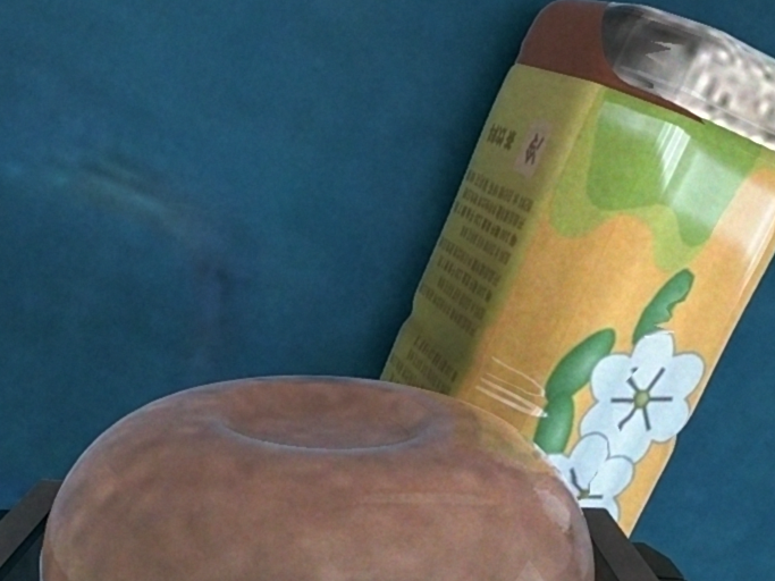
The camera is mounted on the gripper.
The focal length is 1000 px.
Input: How much approach distance remains between the fingertips and the tea bottle at (630,141)?
Output: 5.6 cm
Input: Sideways move to line up with the tea bottle at (630,141), please.
Output: 5.9 cm right
Input: The tea bottle at (630,141) relative to the end effector axis, up/down, as seen from the wrist camera?
Output: 5.9 cm up
